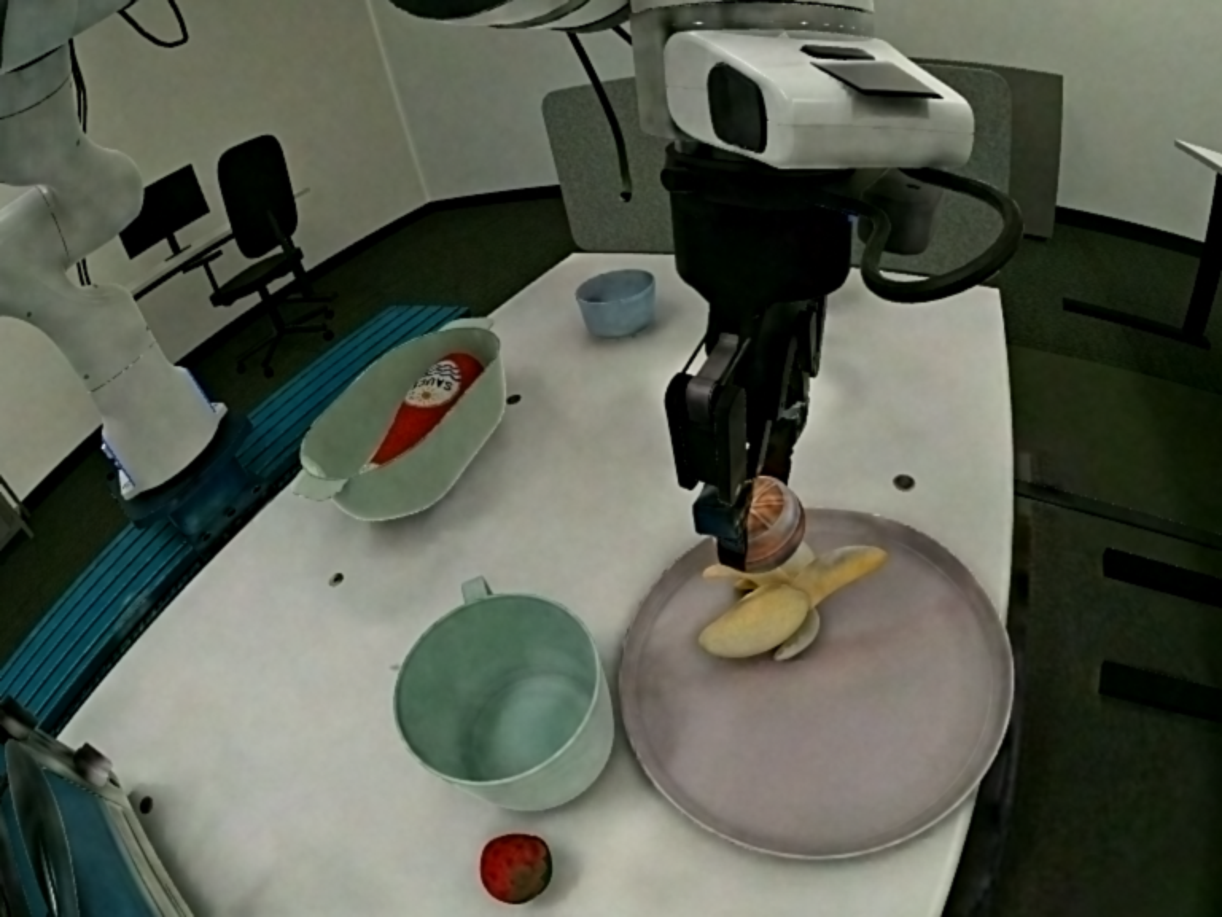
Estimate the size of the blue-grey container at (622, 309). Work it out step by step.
Actual span ≈ 10.2 cm
Edges: (582, 315), (655, 291)
Apparent span = √((655 - 582)² + (315 - 291)²) = 77 px
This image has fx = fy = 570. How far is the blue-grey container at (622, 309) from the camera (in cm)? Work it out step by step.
Depth = focal length × actual span / apparent span = 570 × 10.2 / 77 = 75.5 cm
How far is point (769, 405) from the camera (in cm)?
23.7
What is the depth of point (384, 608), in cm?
46.5
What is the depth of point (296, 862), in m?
0.289
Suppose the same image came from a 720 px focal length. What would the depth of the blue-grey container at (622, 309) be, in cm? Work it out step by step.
Depth = focal length × actual span / apparent span = 720 × 10.2 / 77 = 95.4 cm
